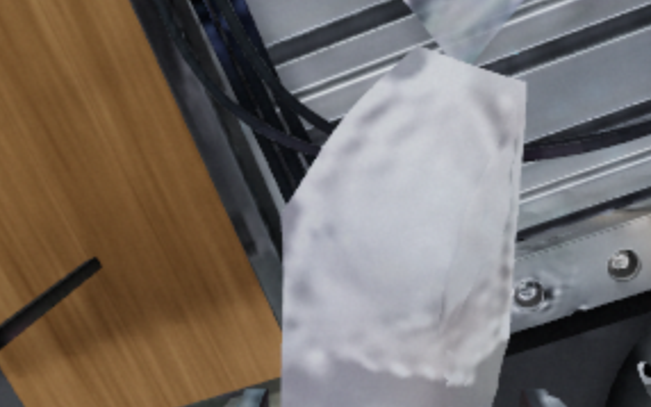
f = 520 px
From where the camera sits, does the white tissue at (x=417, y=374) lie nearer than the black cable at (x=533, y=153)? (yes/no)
yes
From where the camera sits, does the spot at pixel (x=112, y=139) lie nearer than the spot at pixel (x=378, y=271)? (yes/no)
no
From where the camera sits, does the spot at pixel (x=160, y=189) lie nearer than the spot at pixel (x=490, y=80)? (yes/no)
no
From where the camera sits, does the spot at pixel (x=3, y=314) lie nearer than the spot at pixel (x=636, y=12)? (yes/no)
no
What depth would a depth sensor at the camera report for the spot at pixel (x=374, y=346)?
about 10.7 cm
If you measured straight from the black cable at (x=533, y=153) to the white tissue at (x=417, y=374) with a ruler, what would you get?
about 9.9 cm
